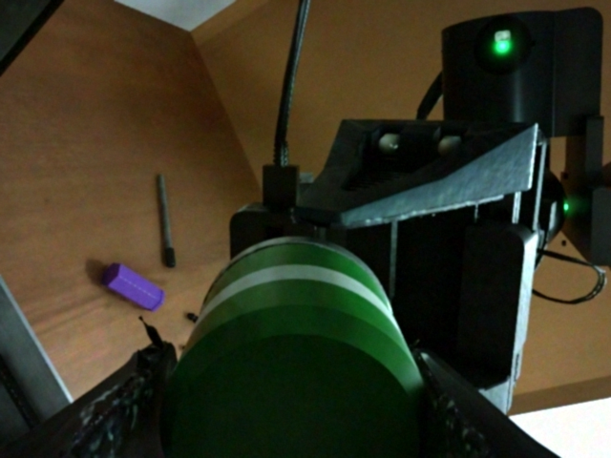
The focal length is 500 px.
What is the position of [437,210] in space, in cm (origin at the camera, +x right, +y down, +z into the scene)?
(3.5, -0.5, 13.2)

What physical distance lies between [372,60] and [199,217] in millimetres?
393

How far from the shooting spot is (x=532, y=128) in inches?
5.86

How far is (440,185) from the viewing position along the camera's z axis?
13.1cm

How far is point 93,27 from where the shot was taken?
2.178ft

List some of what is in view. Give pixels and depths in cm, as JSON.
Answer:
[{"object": "purple hexagonal prism", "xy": [147, 298], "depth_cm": 52.3}, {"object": "long thin rod", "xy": [168, 251], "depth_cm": 60.6}]

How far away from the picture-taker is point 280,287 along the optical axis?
8.5cm

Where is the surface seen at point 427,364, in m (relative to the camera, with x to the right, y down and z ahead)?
(0.022, 0.024, 0.089)

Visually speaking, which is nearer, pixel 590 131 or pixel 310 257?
pixel 310 257

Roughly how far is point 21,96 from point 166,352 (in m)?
0.517

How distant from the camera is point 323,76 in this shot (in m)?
0.863

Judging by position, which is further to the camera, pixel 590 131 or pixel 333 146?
pixel 590 131

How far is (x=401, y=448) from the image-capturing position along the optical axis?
0.259ft

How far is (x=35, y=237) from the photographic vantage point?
0.457m

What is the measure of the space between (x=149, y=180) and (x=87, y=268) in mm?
178

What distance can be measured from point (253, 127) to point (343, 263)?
843 millimetres

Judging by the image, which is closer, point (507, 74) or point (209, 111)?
point (507, 74)

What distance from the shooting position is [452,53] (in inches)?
9.69
